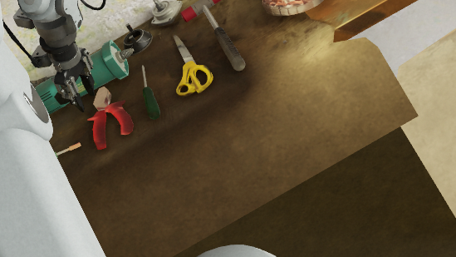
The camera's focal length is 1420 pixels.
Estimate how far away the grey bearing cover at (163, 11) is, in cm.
315.6
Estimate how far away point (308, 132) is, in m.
2.658
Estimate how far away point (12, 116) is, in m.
2.386
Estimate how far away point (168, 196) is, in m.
2.675
